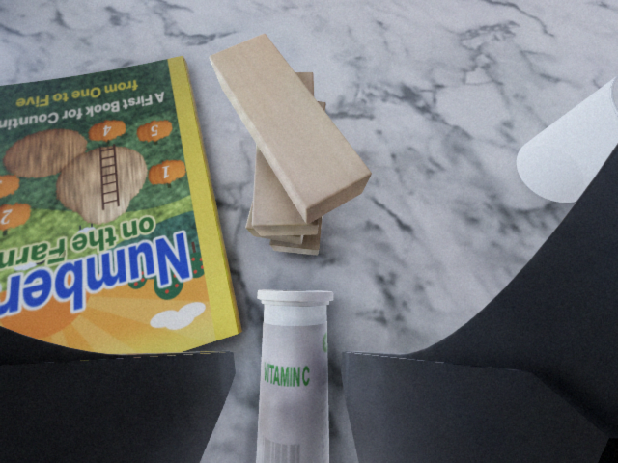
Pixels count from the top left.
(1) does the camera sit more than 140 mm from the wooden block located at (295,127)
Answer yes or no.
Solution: no
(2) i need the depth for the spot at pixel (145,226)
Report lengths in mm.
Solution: 123 mm
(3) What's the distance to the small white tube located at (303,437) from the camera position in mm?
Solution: 78 mm
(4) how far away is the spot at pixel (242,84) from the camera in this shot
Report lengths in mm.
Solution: 83 mm
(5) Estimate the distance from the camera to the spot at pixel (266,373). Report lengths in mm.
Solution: 86 mm
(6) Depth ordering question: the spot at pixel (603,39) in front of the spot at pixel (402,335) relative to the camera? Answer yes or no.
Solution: no
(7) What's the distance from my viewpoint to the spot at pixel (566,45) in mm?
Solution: 170 mm
